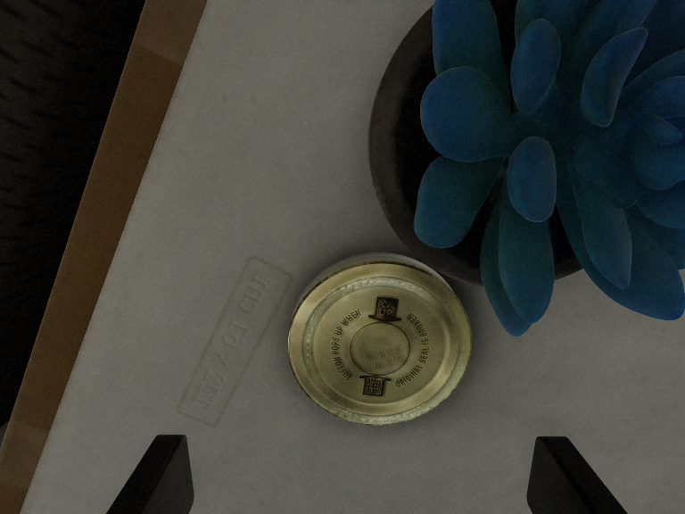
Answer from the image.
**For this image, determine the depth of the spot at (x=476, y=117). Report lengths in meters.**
0.052 m

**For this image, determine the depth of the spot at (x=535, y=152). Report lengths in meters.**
0.050 m

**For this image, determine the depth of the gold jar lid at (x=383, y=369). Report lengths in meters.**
0.133 m

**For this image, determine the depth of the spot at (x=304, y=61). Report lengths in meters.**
0.114 m

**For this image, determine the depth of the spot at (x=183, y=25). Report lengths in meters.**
0.147 m

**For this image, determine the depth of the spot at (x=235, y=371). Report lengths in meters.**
0.146 m

